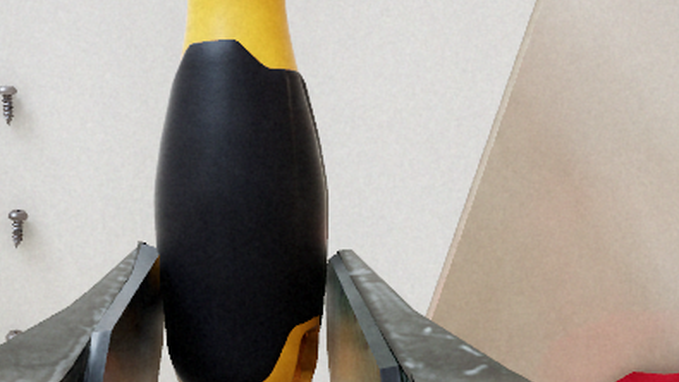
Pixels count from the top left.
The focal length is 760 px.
In this photo, of the surface at (78, 310) and the surface at (518, 4), the one closer to the camera is the surface at (78, 310).
Taking depth into account, the surface at (440, 348) and the surface at (110, 69) are 17.8 centimeters apart.
distance from the surface at (518, 4) to the surface at (518, 50) is roughly 1.5 centimeters
